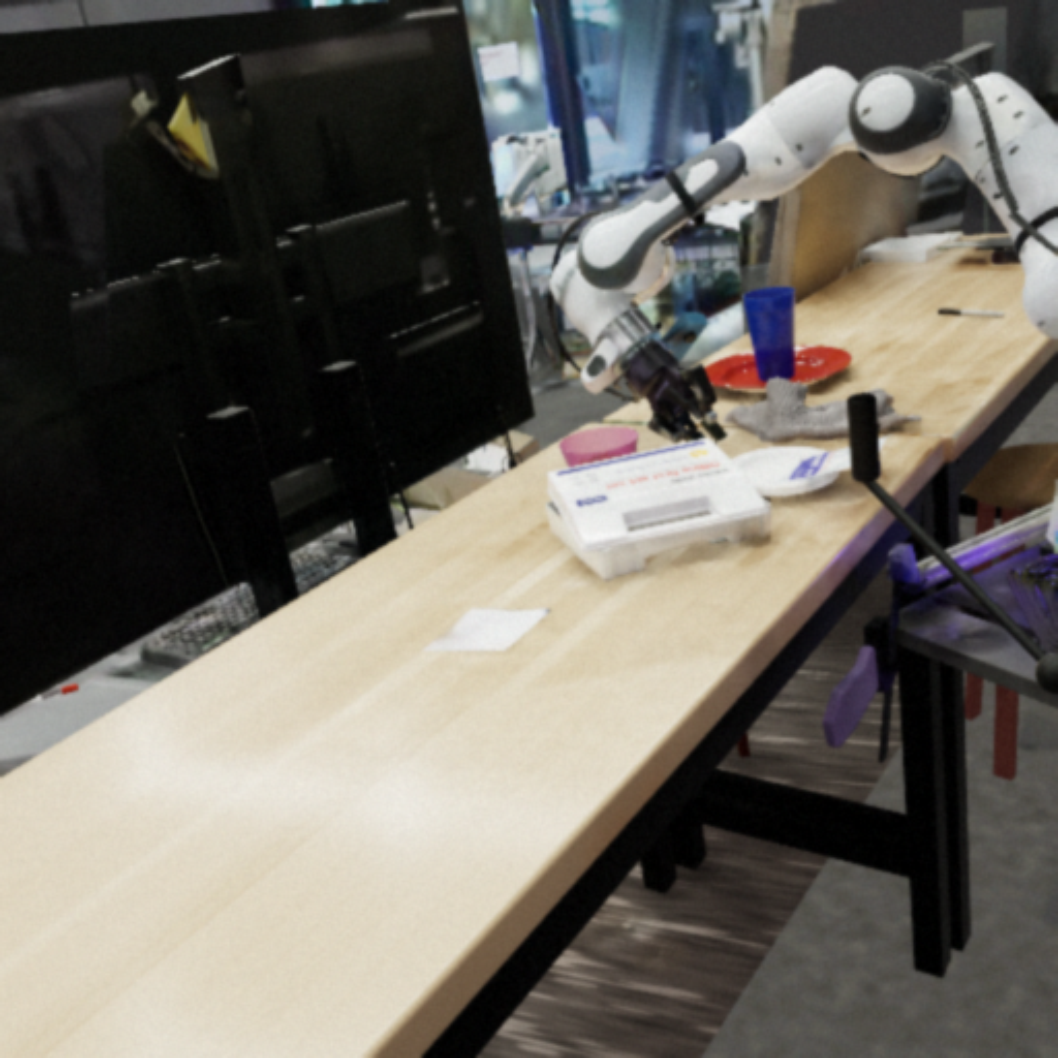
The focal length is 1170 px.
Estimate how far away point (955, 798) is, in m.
1.89
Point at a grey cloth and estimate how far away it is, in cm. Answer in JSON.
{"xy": [784, 410], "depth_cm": 175.8}
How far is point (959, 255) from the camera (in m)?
2.79
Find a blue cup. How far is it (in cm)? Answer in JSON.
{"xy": [769, 310], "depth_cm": 196.6}
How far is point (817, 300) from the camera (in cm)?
258.2
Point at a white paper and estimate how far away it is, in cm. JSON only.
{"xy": [486, 623], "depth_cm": 132.3}
